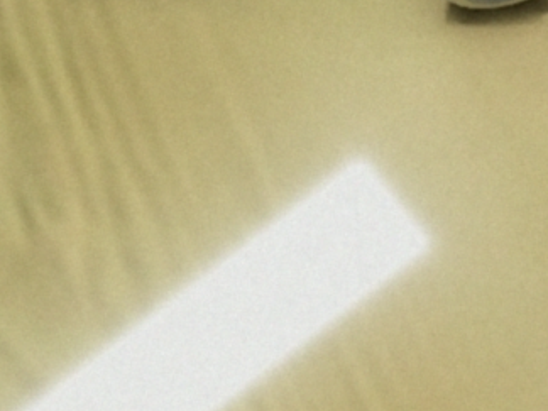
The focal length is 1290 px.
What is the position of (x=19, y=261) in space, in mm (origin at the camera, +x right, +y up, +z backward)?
(-54, -12, -273)

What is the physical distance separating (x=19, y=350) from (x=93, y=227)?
3.0cm

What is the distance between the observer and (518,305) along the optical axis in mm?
261

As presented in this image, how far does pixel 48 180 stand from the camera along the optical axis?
27.7 cm

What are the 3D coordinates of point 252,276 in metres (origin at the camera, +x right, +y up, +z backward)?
(-0.004, -0.015, -0.267)

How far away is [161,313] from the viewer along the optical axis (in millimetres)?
267

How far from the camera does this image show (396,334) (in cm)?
26.2

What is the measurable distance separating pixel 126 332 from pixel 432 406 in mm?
64

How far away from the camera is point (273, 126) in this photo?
0.275m

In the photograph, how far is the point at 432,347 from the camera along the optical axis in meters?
0.261

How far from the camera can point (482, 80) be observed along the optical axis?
0.273 metres

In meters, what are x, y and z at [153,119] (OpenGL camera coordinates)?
(-0.026, 0.019, -0.278)

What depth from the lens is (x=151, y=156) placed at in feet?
0.905

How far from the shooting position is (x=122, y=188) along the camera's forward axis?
0.275 meters
